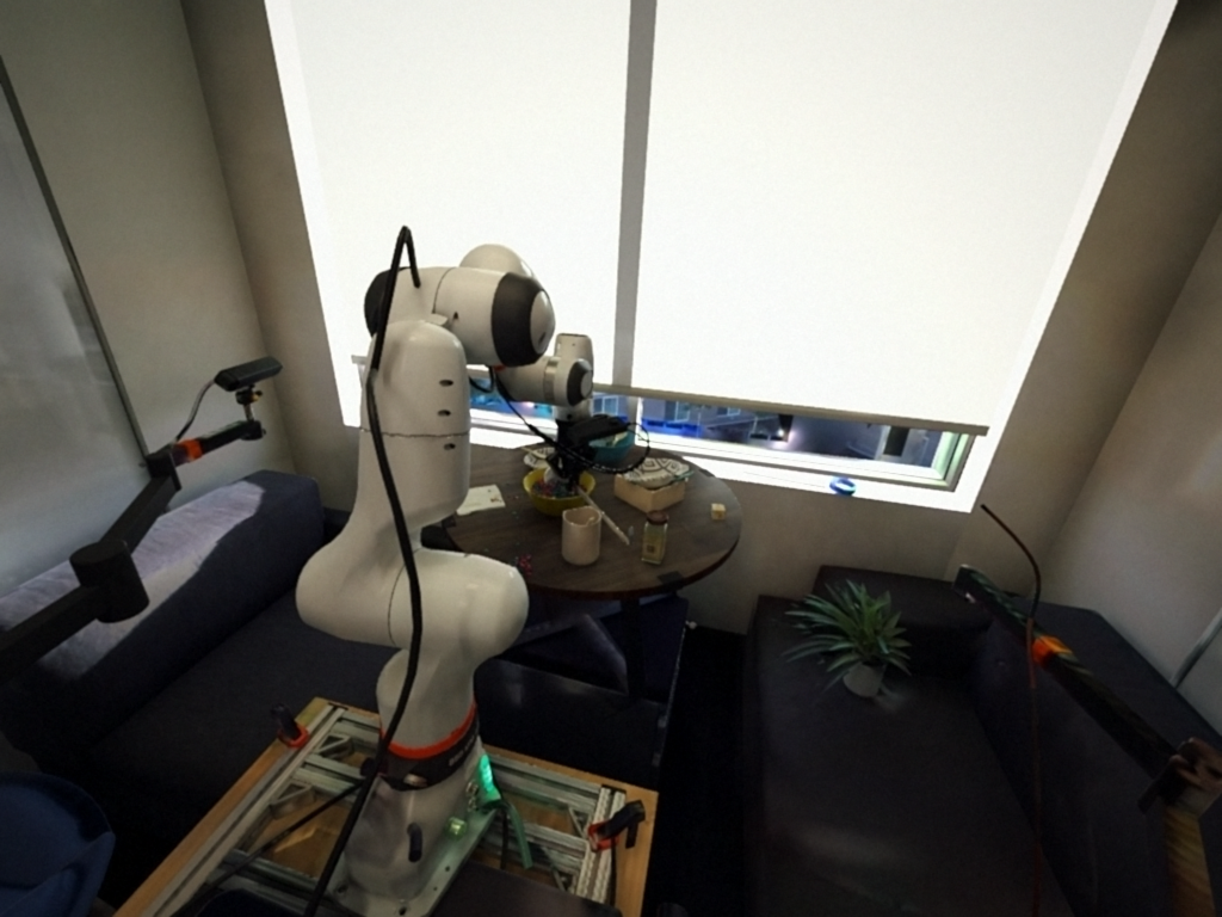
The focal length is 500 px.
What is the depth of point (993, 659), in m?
1.520
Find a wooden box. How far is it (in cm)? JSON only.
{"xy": [655, 499], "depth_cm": 124.5}
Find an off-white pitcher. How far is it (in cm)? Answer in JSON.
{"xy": [585, 553], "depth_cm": 103.0}
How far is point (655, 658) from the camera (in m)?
1.369
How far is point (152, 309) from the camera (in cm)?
171.0
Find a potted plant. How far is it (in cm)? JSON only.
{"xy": [869, 666], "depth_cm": 153.1}
